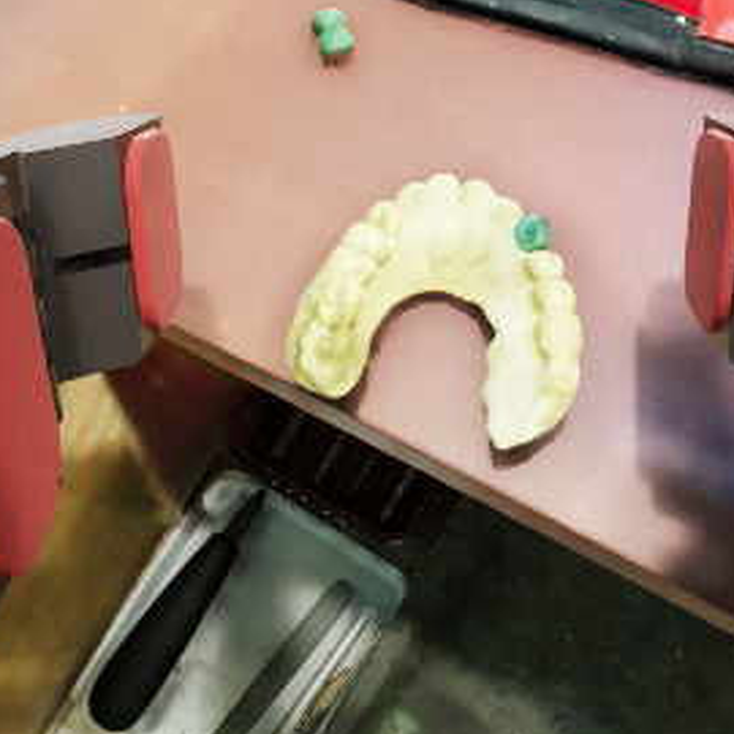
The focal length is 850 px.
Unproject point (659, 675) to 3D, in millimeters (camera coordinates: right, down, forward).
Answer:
(127, 131, 335)

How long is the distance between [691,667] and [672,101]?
23.9 centimetres

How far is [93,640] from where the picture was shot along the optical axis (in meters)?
0.363

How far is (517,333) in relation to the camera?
7.53 inches

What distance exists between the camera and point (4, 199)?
0.288 feet

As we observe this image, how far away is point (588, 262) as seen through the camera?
209 mm

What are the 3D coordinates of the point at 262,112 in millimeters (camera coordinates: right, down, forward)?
(-30, -73, 237)

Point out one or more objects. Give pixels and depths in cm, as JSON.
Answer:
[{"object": "flat file", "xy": [275, 683], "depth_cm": 35.2}, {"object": "dark slotted container", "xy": [251, 441], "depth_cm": 39.7}, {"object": "yellow dental arch cast", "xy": [466, 232], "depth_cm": 20.5}]

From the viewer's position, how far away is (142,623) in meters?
0.353

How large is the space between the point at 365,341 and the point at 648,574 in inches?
3.27

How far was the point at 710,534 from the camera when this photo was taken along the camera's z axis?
0.180m

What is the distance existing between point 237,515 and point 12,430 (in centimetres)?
29.9

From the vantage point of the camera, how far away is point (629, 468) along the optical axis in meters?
0.188

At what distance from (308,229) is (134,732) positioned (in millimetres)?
257

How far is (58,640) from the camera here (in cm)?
33.0
